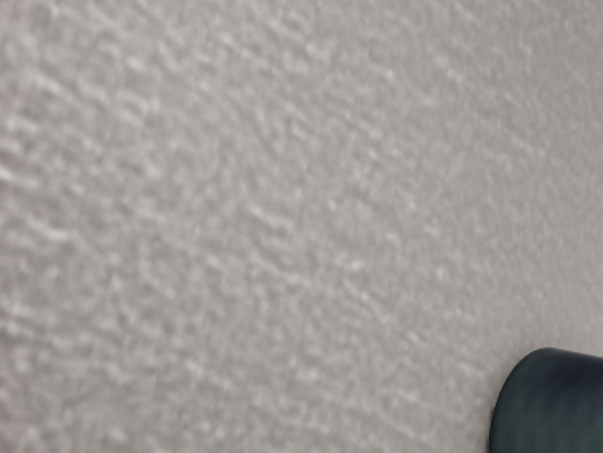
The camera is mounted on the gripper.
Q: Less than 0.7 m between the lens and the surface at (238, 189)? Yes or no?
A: Yes
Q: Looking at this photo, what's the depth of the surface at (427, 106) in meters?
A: The distance between the camera and the surface at (427, 106) comes out to 0.386 m.
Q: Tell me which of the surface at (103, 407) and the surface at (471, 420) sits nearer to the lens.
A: Between the surface at (103, 407) and the surface at (471, 420), the one that comes first in depth is the surface at (103, 407).
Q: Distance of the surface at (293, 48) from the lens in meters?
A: The estimated depth of the surface at (293, 48) from the camera is 0.343 m.
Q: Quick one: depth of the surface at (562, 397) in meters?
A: From the look of it, the surface at (562, 397) is 0.406 m from the camera.
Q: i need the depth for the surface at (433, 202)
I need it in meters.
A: The surface at (433, 202) lies at roughly 0.391 m from the camera.
